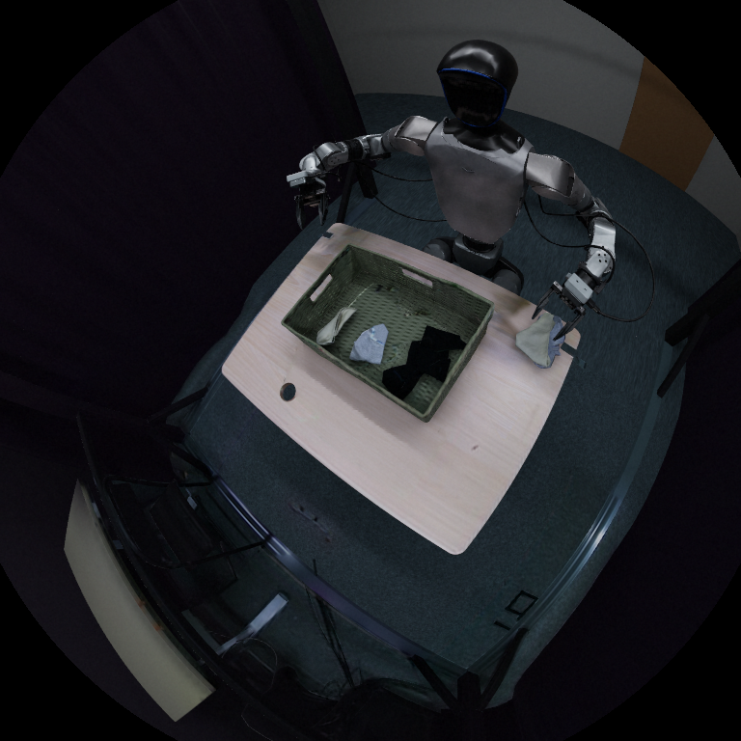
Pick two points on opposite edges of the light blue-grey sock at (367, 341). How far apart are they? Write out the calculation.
Physical size ≈ 6.8 cm
Edges: (357, 339), (384, 346)
Size in pixels = √((384 − 357)² + (346 − 339)²) = 28 px
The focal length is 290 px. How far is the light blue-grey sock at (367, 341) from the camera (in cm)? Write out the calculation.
Depth = focal length × physical size ÷ size in pixels = 290 × 6.8 ÷ 28 = 70.4 cm
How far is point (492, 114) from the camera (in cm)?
28.5
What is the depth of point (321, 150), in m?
0.54
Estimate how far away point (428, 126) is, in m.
0.41
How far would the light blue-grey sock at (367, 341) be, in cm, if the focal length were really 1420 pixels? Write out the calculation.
Depth = focal length × physical size ÷ size in pixels = 1420 × 6.8 ÷ 28 = 344.9 cm
